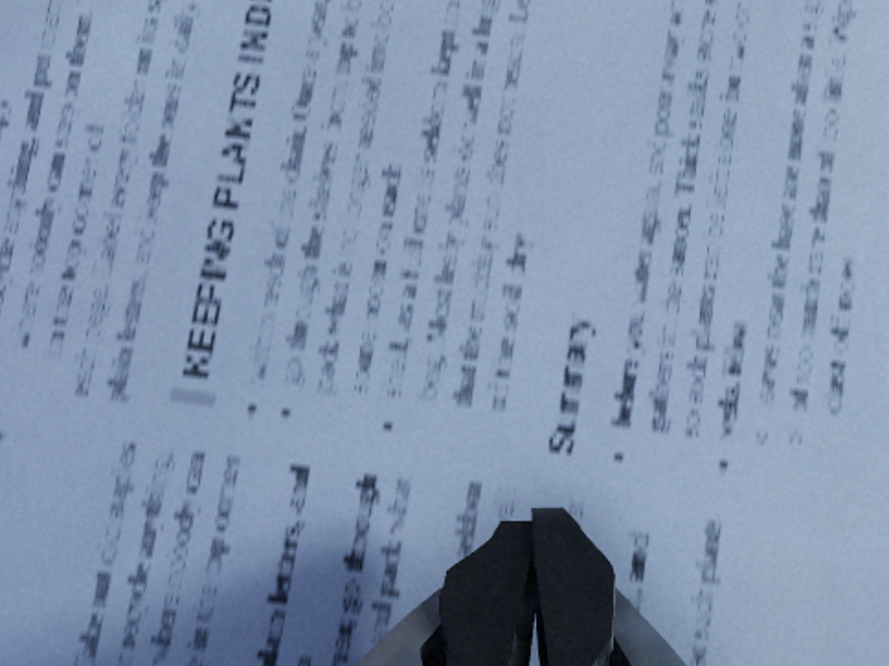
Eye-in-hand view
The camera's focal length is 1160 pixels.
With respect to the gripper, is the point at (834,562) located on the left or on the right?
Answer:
right
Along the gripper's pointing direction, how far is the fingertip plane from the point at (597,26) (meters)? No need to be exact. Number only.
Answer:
0.07
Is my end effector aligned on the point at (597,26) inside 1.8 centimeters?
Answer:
Nope.
